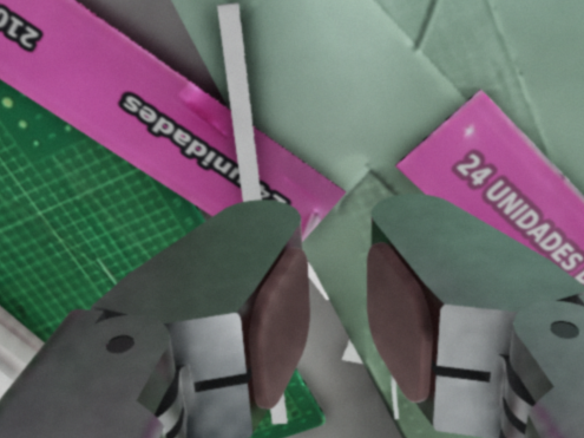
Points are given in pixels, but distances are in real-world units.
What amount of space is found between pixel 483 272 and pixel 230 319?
0.169ft

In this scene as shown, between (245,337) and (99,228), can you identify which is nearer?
(245,337)

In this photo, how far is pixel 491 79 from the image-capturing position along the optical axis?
0.894 ft

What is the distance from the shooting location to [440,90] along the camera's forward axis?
275mm

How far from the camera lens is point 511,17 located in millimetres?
260

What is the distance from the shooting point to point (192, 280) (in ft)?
0.48

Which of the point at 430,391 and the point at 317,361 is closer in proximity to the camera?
the point at 430,391

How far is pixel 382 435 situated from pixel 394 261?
0.806ft

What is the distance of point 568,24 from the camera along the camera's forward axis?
26.1cm

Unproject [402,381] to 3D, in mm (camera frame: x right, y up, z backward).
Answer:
(24, -36, -156)

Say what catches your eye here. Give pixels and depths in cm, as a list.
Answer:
- thin white strip (238, 117): 27.7 cm

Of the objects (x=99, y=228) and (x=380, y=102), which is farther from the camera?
(x=99, y=228)

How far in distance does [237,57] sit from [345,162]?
6.2cm

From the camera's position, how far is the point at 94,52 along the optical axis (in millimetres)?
269

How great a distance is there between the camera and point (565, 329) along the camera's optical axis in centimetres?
12.3

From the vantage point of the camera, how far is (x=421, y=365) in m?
0.14

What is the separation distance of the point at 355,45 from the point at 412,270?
0.473 feet

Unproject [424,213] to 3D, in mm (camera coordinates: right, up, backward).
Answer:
(31, 1, -166)
